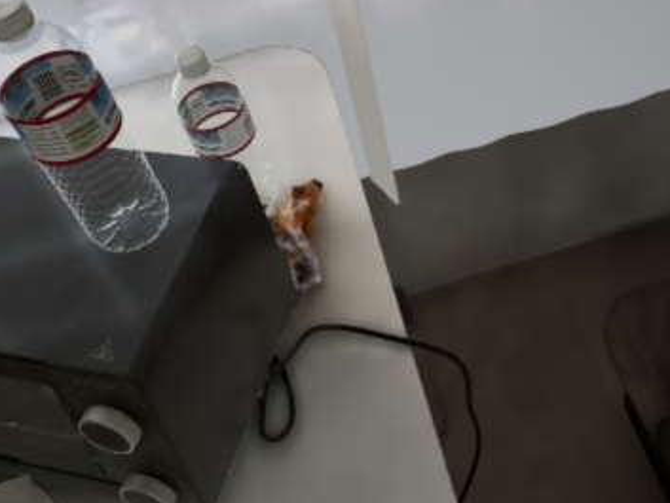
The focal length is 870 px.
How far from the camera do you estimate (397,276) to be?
1.683 metres

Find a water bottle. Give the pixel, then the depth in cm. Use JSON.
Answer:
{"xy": [67, 88], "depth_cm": 53.6}

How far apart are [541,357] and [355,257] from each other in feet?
2.728

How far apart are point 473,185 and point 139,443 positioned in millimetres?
1005

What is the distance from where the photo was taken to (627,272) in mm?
1661

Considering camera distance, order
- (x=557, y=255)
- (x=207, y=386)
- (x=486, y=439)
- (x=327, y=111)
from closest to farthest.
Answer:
(x=207, y=386)
(x=327, y=111)
(x=486, y=439)
(x=557, y=255)

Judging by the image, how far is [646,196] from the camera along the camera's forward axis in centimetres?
166.1

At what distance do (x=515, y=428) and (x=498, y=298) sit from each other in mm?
278

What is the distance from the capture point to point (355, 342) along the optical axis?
80.1 centimetres

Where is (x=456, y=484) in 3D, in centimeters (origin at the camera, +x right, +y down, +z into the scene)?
(20.8, 40.1, 147.0)

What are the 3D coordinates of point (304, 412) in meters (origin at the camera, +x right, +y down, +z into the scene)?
(-0.027, 0.143, 0.767)

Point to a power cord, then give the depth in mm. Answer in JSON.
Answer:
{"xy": [477, 429], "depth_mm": 944}

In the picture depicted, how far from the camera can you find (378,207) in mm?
1522

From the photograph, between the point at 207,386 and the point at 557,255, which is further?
the point at 557,255

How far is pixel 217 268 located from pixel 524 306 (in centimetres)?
109.9

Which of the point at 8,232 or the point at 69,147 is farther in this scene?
the point at 8,232

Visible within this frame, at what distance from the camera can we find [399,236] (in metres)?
1.593

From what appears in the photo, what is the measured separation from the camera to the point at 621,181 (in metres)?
1.610

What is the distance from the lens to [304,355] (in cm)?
80.3
